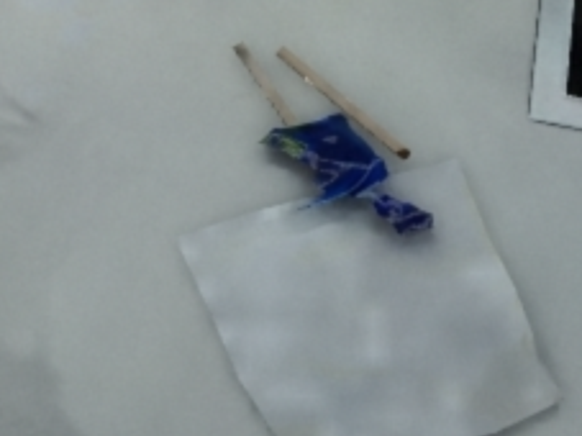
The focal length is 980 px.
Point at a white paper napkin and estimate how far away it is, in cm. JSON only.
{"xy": [344, 309], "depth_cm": 41.6}
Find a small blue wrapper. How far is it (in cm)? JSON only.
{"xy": [332, 152], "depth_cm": 43.6}
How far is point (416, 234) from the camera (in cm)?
43.4
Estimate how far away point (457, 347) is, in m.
0.418
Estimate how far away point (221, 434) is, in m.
0.394
